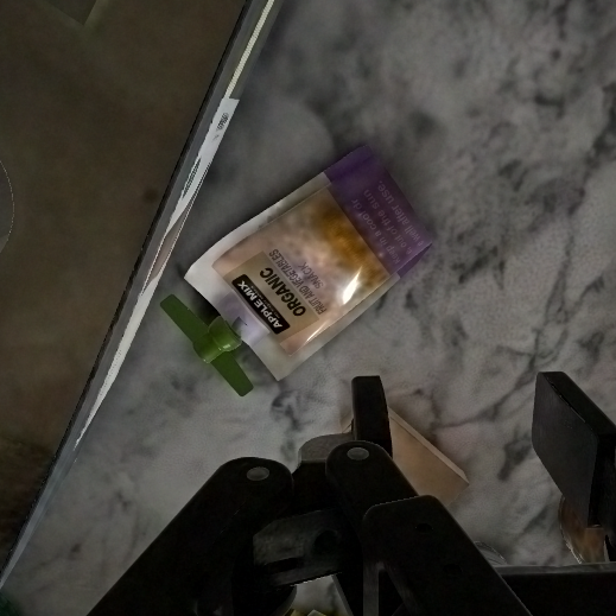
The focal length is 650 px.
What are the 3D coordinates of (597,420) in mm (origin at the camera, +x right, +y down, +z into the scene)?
(60, 24, 133)

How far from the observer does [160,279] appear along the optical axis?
33.3 centimetres

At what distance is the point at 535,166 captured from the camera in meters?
0.322

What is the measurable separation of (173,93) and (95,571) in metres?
0.270

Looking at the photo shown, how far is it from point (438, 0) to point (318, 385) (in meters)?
0.198

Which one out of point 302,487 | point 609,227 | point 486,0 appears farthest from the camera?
point 609,227

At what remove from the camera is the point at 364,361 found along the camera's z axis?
1.144 ft

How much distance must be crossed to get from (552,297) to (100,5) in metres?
0.261

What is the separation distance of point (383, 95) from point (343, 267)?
0.084 m

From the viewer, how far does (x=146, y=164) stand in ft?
1.031

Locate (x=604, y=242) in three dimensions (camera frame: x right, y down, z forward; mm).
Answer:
(155, -34, 334)

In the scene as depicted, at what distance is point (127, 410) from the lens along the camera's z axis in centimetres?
35.2

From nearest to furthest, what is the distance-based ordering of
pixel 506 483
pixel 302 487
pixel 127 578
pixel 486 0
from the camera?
pixel 127 578, pixel 302 487, pixel 486 0, pixel 506 483

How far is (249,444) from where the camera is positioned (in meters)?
0.360

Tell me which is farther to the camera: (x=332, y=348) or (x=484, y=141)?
(x=332, y=348)

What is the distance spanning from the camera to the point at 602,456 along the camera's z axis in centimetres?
12.7

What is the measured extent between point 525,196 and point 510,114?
0.041 m

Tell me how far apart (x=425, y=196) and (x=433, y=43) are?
0.233ft

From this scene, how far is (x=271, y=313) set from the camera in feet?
1.093

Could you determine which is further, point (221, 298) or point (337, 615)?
point (337, 615)

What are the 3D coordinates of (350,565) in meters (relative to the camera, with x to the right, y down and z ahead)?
(0.008, 0.048, 0.119)

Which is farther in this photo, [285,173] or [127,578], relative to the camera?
[285,173]

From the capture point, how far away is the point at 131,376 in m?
0.347
